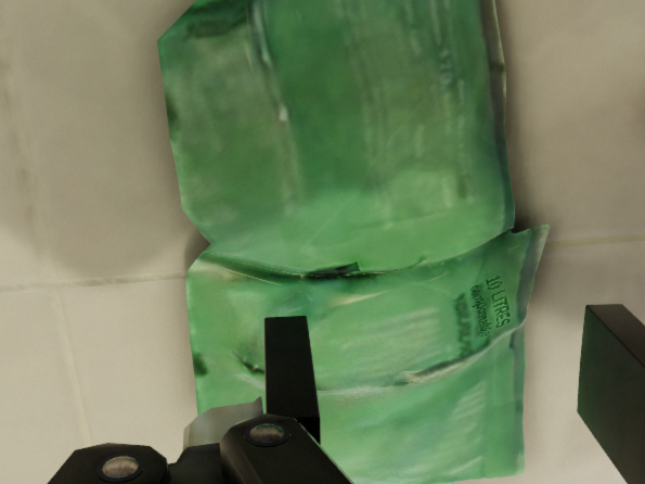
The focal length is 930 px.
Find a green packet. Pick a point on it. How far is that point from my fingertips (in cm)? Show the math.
Where the fingertips would meet: at (443, 353), depth ~ 16.8 cm
Green packet: at (422, 359), depth ~ 25.9 cm
Ahead = object depth - fingertip depth = 25.9 - 16.8 = 9.1 cm
Right of the fingertips ~ 1.0 cm
Down from the fingertips ~ 1.7 cm
Distance = sqrt(ahead**2 + right**2 + down**2) = sqrt(9.1**2 + 1.0**2 + 1.7**2) = 9.3 cm
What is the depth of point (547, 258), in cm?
27.0
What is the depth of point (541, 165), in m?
0.25
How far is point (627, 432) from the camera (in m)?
0.15
